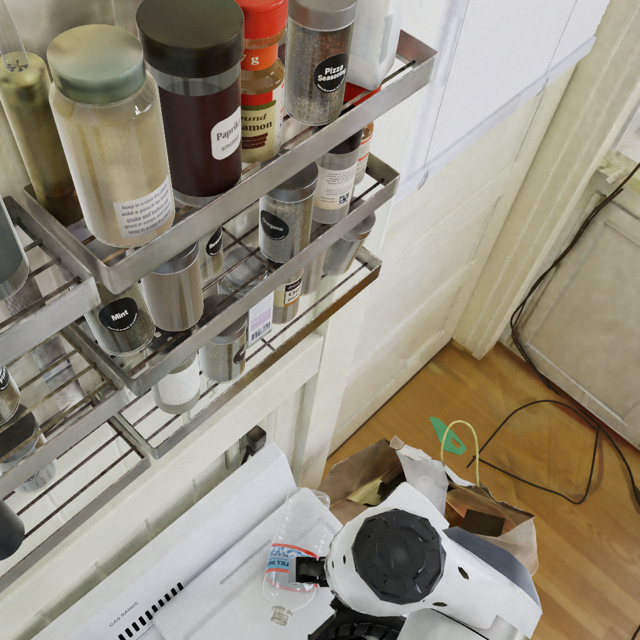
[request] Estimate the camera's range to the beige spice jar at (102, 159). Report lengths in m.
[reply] 0.35
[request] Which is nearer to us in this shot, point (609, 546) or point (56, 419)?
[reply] point (56, 419)
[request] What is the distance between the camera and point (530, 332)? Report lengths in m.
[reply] 2.24
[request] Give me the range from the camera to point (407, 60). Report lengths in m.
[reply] 0.54
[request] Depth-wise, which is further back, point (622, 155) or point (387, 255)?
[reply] point (622, 155)
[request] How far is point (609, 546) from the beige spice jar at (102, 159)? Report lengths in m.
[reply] 2.08
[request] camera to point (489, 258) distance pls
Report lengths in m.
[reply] 2.02
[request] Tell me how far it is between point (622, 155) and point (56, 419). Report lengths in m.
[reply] 1.57
